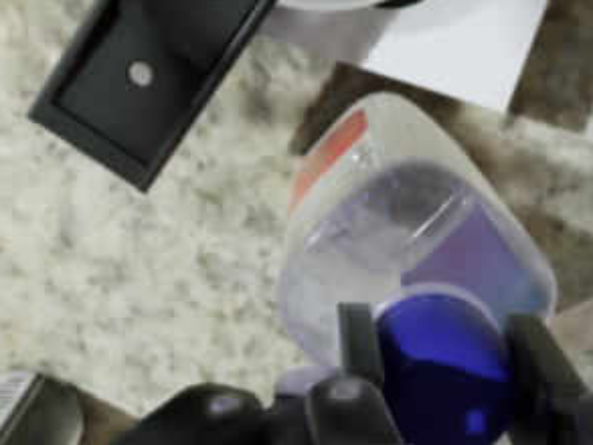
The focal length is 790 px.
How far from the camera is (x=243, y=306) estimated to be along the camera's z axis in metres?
0.356

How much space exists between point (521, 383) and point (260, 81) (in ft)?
0.672

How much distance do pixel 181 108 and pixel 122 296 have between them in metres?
0.155

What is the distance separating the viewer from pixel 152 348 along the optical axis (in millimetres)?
363

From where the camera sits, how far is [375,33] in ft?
0.831

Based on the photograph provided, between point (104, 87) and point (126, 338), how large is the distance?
0.554 feet

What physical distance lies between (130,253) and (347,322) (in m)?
0.212

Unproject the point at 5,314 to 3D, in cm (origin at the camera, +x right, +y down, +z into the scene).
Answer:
(-13.0, 4.1, 35.9)

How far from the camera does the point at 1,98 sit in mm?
329

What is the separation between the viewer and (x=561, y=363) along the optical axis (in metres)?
0.143

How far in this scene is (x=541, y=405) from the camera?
0.138 meters

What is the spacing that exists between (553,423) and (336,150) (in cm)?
13.9

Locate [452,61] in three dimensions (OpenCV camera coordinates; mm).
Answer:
(51, -52, 255)

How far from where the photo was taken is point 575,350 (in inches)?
12.71

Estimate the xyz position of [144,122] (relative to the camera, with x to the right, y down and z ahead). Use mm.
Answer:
(-42, -28, 223)

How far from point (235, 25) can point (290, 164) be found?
0.429 feet

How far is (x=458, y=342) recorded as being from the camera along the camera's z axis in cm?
14.7

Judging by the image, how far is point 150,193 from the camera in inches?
13.42
